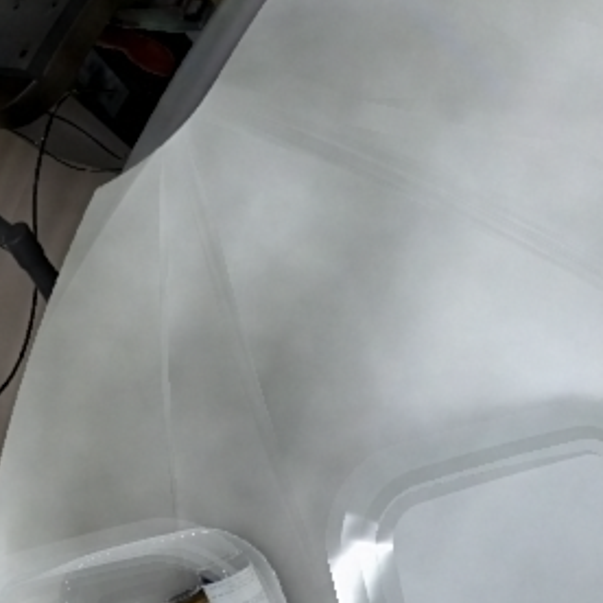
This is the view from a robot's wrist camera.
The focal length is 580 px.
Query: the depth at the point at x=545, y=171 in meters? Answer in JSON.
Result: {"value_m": 0.251}
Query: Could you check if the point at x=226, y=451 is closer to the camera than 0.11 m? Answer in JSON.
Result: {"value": false}
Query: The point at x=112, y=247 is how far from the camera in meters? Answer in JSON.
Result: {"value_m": 0.281}
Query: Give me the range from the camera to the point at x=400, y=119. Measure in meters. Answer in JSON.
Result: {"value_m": 0.267}
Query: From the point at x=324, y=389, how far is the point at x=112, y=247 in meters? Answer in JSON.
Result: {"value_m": 0.128}
